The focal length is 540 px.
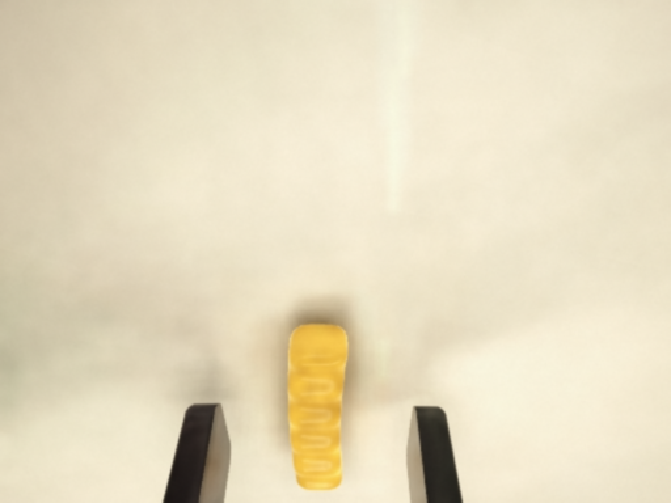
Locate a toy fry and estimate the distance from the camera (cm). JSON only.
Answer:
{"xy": [311, 367], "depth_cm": 10.9}

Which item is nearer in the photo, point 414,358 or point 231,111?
point 231,111

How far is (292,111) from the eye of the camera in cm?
8.8

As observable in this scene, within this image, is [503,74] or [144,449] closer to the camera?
[503,74]

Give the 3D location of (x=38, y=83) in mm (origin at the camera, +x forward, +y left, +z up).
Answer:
(85, 47, 26)

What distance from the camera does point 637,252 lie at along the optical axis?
0.106 metres

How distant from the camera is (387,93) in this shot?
86mm

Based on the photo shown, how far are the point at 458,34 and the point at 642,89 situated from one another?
0.104 feet

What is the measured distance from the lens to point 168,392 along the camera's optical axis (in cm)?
13.2

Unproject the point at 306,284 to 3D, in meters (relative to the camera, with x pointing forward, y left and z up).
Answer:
(0.111, 0.006, -0.007)

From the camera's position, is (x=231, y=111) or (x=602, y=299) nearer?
(x=231, y=111)

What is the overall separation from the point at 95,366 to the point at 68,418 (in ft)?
0.078

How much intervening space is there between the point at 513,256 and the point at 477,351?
0.028 metres

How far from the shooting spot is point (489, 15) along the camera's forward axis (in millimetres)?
79

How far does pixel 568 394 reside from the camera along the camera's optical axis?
13.3 centimetres

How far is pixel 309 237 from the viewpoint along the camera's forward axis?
104 mm

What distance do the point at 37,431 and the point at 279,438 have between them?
6.4cm

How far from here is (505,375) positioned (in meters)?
0.129
